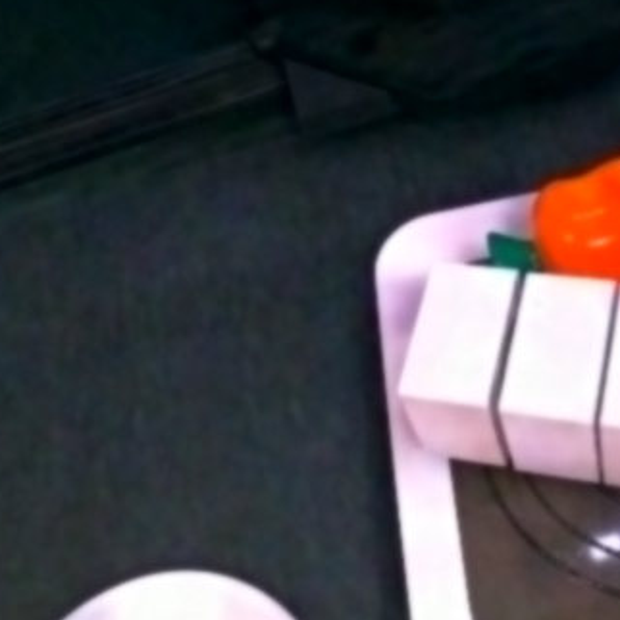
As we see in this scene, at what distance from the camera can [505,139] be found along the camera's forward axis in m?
0.337

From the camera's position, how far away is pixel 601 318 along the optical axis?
0.677 ft

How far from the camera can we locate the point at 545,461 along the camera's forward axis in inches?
8.69

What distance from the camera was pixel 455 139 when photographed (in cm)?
34.3

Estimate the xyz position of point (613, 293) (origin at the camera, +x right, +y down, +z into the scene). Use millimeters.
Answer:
(69, -4, 209)

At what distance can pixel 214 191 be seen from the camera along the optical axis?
0.364 m

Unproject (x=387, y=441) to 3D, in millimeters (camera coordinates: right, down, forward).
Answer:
(24, 40, 288)

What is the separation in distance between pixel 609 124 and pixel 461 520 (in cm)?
16.7

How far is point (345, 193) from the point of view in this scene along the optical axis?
13.59 inches

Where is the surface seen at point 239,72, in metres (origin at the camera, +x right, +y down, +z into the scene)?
(-0.026, -0.092, 0.369)

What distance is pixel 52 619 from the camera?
0.291 meters

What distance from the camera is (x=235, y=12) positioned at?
0.419 meters

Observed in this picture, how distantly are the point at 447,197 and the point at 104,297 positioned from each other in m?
0.129

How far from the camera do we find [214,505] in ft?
0.966

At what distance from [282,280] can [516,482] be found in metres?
0.129
